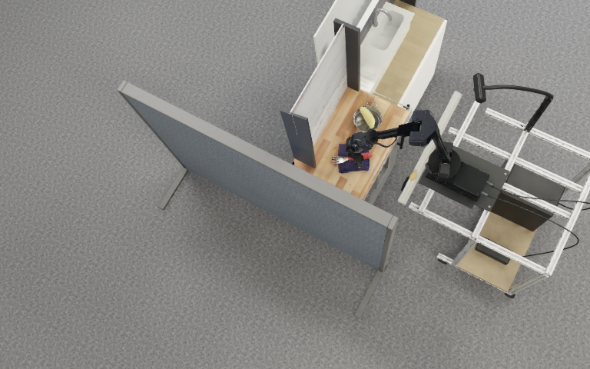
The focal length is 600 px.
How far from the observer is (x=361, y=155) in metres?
2.043

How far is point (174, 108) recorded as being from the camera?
1.983 m

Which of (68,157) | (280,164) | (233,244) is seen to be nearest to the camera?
(280,164)

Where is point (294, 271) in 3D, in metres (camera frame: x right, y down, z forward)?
(-0.002, 0.383, 2.622)

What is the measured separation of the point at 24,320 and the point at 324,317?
1346 millimetres

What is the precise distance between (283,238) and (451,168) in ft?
3.124

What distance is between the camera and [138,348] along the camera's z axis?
8.506 feet

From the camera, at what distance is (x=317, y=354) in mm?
2509

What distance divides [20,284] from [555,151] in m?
2.495

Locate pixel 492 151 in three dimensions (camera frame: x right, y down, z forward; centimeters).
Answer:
(69.3, -11.4, 209.4)

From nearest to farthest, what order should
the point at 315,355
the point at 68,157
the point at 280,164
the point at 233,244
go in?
the point at 280,164 → the point at 315,355 → the point at 233,244 → the point at 68,157

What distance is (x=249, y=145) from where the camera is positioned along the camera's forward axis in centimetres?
191.6

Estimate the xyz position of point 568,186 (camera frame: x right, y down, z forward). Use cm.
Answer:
(93.0, 0.7, 203.3)

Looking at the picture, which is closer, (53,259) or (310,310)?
(310,310)

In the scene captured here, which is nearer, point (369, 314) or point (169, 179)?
point (369, 314)

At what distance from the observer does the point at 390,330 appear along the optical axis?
2.507 metres

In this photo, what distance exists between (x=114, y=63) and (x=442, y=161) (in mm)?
1850

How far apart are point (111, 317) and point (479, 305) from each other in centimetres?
159.3

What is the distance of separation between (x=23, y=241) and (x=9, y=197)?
0.235 metres

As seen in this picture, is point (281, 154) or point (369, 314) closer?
point (369, 314)

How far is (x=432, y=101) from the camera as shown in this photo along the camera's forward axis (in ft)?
9.162

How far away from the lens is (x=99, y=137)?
9.564 feet

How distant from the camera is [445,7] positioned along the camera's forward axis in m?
2.931
